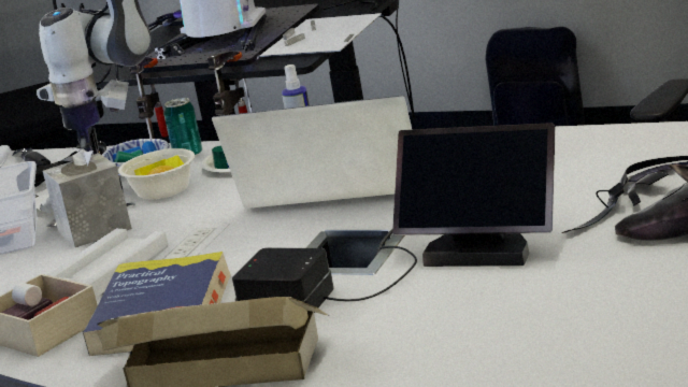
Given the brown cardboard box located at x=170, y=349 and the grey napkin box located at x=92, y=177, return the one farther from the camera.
the grey napkin box
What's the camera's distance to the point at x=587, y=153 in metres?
approximately 2.42 m
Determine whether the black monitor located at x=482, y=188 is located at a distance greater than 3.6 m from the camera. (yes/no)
no
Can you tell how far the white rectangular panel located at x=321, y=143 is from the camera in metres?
approximately 2.29 m
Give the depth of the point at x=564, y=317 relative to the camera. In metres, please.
approximately 1.83 m
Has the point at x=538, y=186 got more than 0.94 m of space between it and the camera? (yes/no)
yes
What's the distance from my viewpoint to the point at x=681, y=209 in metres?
approximately 1.99 m
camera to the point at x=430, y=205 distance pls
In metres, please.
approximately 2.06 m
